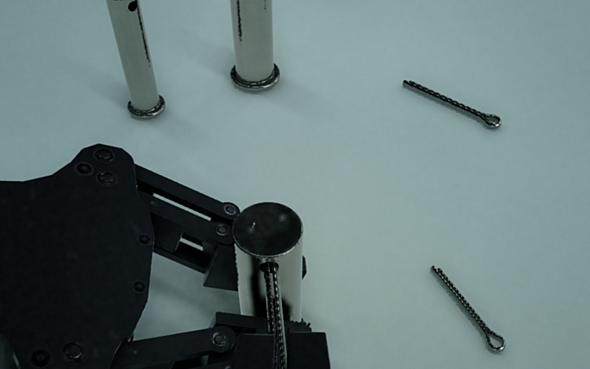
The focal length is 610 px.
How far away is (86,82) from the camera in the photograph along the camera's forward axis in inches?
12.29

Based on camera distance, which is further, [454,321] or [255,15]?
[255,15]

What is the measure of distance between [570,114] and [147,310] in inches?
8.56

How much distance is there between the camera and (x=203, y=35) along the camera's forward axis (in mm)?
341

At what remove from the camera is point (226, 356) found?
171 millimetres

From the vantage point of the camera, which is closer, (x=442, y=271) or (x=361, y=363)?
(x=361, y=363)

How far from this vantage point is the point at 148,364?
0.159 m

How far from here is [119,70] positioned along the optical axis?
1.047ft

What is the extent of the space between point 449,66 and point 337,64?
2.33 inches

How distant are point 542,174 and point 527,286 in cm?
6.2

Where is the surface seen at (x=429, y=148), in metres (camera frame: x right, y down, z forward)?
(0.062, -0.016, 0.279)

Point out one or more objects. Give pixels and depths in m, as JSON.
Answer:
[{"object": "silver cotter pin", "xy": [279, 313], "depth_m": 0.152}, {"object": "thick silver metal pin", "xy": [257, 23], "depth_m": 0.281}, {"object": "thin silver metal pin", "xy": [122, 4], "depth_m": 0.249}]

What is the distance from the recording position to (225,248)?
192 mm

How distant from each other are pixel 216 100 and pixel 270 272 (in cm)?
15.6

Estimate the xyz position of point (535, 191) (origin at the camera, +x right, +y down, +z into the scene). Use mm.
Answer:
(103, 3, 262)

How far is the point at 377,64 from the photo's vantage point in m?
0.323

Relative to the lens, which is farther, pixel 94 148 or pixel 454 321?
pixel 454 321

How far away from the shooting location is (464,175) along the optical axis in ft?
0.880
